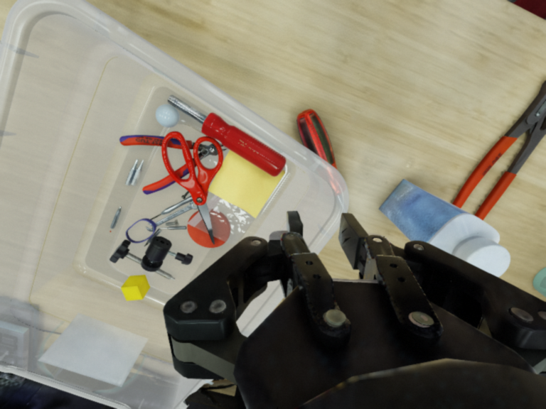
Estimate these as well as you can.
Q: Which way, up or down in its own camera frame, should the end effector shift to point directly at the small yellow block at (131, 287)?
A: down
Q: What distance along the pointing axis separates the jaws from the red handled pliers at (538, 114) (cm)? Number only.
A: 15.5
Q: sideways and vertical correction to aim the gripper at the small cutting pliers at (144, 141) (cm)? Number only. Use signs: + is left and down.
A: [19.4, -3.8]
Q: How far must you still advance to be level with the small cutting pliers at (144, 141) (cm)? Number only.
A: 15.3
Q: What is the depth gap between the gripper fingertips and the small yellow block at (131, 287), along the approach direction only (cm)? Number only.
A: 14.1
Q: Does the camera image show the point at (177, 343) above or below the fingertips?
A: below
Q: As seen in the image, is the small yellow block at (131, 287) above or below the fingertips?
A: below
